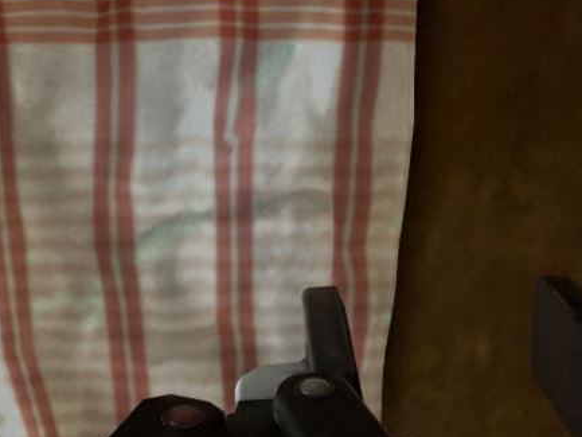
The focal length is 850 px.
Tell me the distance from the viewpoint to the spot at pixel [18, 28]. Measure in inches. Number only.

7.5

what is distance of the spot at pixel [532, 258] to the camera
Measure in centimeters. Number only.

22.2

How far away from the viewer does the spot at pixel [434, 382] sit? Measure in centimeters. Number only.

23.1

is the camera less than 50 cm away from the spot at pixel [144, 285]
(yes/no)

Yes

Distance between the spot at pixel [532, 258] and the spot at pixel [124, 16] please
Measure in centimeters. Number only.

11.9

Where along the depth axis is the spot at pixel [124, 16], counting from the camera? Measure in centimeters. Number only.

19.2

